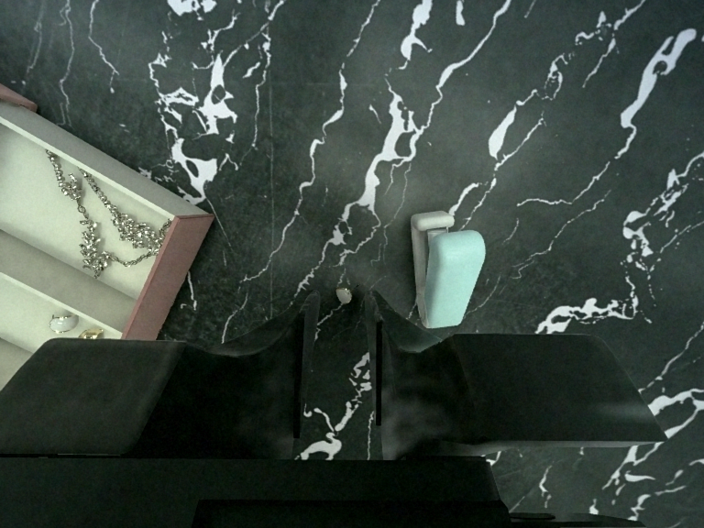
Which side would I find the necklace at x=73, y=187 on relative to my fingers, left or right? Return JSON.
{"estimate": "left"}
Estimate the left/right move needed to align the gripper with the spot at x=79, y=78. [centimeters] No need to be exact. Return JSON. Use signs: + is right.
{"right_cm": -14}
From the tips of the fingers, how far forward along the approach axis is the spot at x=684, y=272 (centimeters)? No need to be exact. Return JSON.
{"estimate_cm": 2}
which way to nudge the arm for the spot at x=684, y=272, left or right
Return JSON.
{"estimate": "right"}
